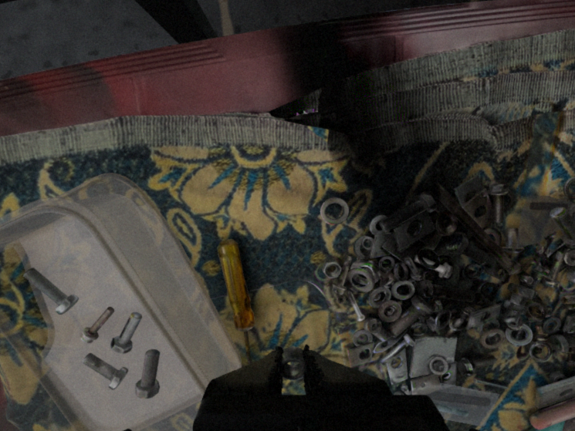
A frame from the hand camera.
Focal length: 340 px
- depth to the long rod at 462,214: 0.28 m
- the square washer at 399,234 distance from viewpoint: 0.29 m
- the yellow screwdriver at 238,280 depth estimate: 0.28 m
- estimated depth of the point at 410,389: 0.33 m
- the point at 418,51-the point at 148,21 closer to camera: the point at 418,51
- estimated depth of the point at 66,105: 0.27 m
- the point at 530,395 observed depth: 0.34 m
